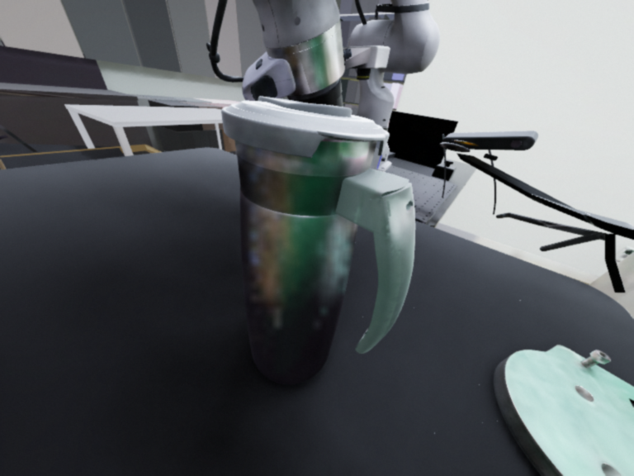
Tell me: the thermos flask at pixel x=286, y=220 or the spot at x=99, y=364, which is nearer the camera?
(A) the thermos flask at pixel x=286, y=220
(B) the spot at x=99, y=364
A
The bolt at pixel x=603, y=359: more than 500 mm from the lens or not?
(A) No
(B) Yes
A
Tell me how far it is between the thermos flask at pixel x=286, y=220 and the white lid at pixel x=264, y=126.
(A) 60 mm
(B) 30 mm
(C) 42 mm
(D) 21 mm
C
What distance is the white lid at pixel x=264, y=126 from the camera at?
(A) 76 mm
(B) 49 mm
A
